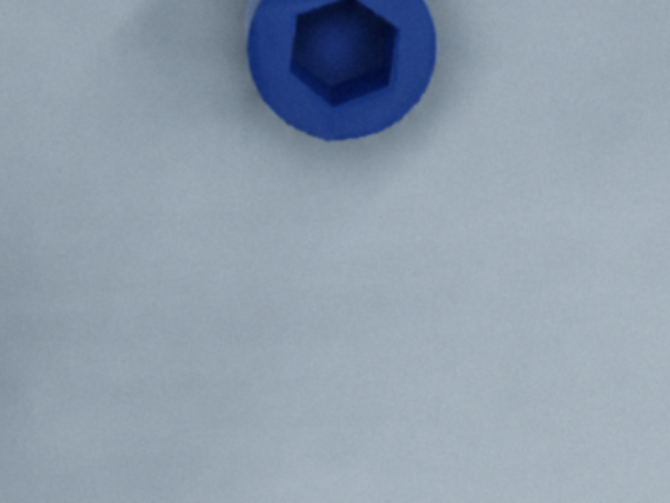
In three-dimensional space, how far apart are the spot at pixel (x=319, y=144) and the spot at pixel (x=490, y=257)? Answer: 1.6 centimeters
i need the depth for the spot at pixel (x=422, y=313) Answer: 15.4 centimeters
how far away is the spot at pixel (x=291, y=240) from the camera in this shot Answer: 15.2 centimeters
